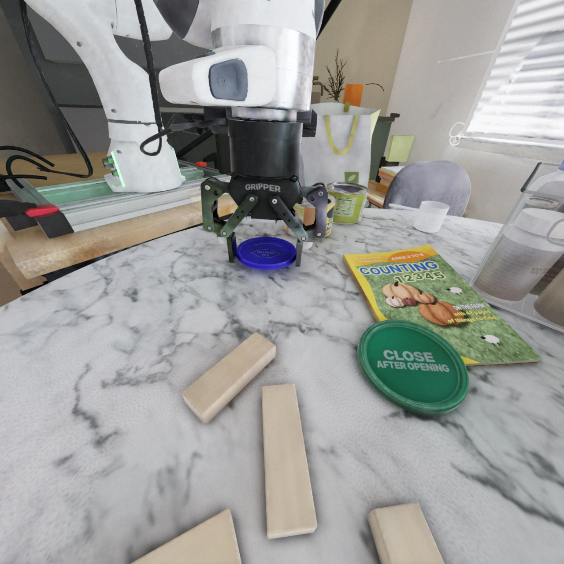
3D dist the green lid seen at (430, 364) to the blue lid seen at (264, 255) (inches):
8.9
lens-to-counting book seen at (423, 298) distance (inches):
10.8
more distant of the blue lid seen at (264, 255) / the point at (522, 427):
blue lid seen at (264, 255)
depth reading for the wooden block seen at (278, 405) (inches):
6.4
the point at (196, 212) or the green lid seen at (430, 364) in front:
green lid seen at (430, 364)
